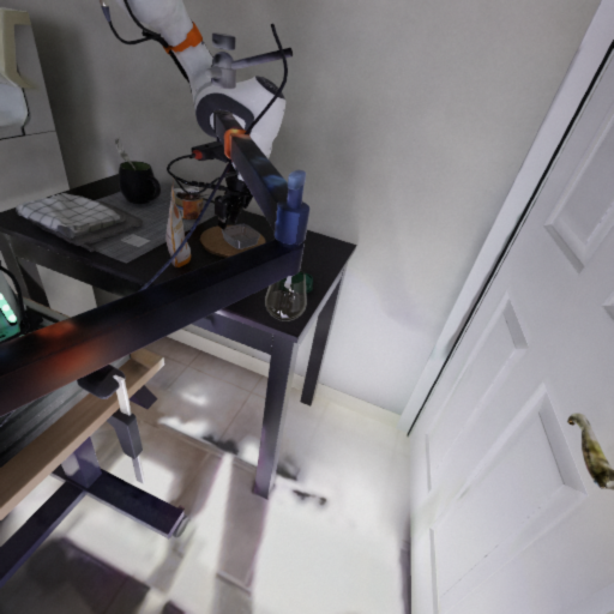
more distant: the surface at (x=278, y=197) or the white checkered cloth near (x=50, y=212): The white checkered cloth near (x=50, y=212).
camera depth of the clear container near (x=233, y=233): 107.8 centimeters.
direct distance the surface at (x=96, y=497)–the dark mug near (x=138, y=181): 92.1 centimeters.
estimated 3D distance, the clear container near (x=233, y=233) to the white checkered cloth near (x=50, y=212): 46.6 centimeters.
